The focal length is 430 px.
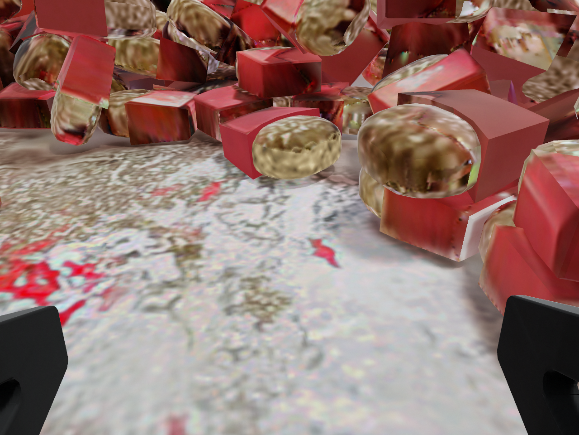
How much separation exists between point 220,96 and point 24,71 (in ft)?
0.61

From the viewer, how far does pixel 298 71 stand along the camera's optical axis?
379 millimetres

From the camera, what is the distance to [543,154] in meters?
0.18

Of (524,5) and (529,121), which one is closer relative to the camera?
(529,121)

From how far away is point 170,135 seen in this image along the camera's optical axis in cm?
38.3

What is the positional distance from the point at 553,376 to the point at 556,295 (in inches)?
4.26

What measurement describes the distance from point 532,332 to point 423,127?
0.16 metres

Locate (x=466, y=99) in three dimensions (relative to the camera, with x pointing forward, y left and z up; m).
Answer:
(0.247, -0.101, 0.068)

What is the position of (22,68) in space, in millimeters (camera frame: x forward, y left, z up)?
(407, 253, 141)

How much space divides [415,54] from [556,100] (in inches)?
4.46

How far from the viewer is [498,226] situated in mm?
196

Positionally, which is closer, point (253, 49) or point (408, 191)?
point (408, 191)

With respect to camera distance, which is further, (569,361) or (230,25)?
(230,25)

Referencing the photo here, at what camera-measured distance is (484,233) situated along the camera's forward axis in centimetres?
21.7

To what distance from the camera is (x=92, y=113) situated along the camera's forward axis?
0.36 meters

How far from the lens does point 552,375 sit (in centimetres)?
7.0

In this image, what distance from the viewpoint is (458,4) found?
0.33m
